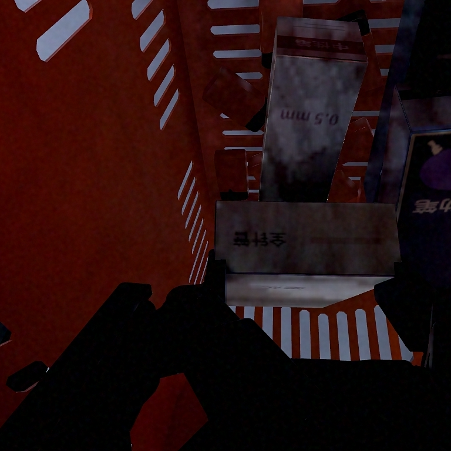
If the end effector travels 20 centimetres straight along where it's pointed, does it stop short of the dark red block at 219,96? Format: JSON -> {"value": false}
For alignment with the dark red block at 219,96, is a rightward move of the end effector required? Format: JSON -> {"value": false}
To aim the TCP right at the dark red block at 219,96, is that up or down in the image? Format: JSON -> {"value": "up"}
